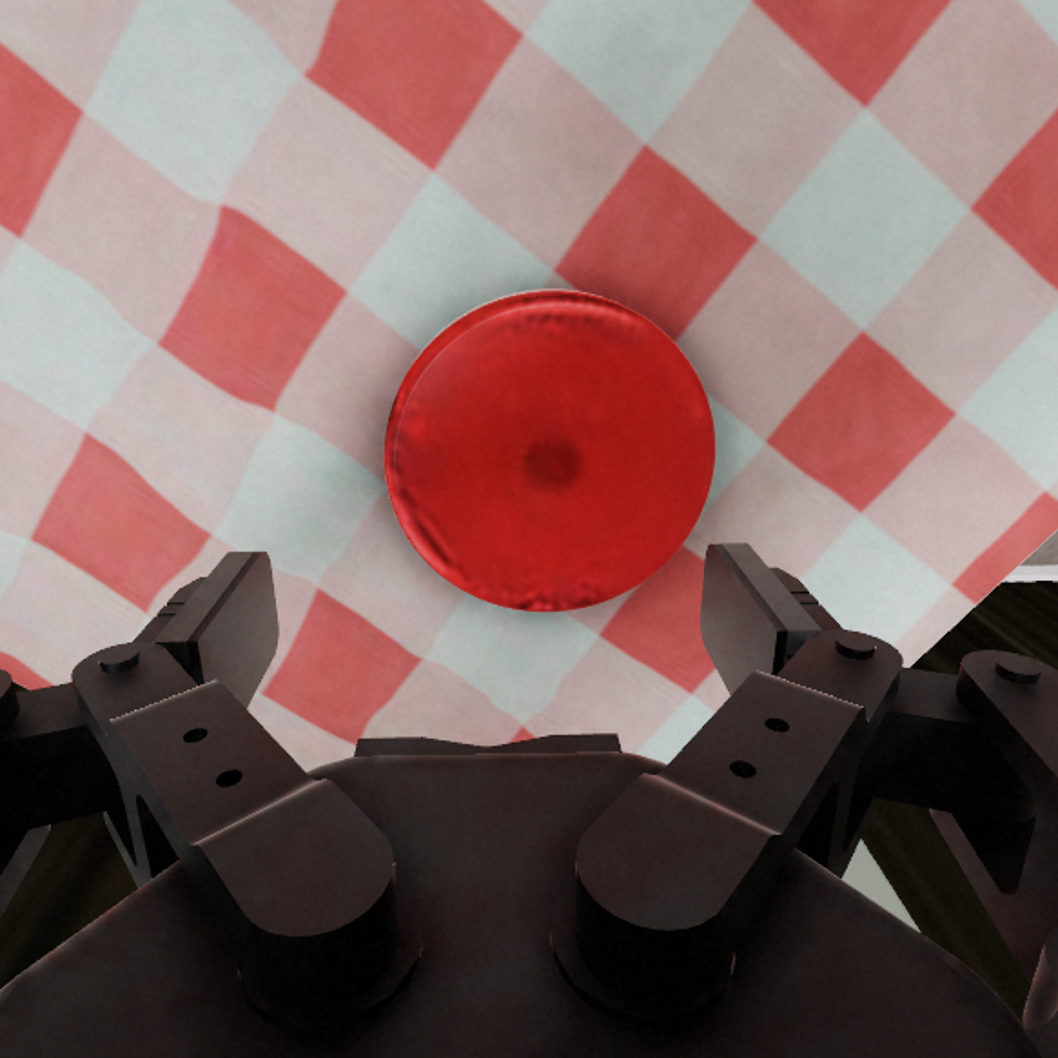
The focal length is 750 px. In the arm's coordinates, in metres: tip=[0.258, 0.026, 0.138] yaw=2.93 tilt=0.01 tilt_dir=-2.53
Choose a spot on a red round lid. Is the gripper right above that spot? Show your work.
Red round lid: at (605, 485)
Spot straight below the gripper: (487, 482)
Error right in the picture: about 0.034 m
Error up in the picture: about -0.002 m
Picture right, in the arm's axes = (cos(yaw), sin(yaw)) = (cos(2.93), sin(2.93)) = (-0.978, 0.210)
Picture up, in the arm's axes = (-sin(yaw), cos(yaw)) = (-0.210, -0.978)
Move = error right * picture right + error up * picture up = 0.034 * (-0.978, 0.210) + (-0.002) * (-0.210, -0.978) = (-0.033, 0.009) m
Goal = tip + move = (0.258, 0.026) + (-0.033, 0.009) = (0.225, 0.035) m
Length of the move = sqrt((-0.033)^2 + 0.009^2) = 0.034 m
Lined up (within 0.02 m)? 0.034 >= 0.02, so no
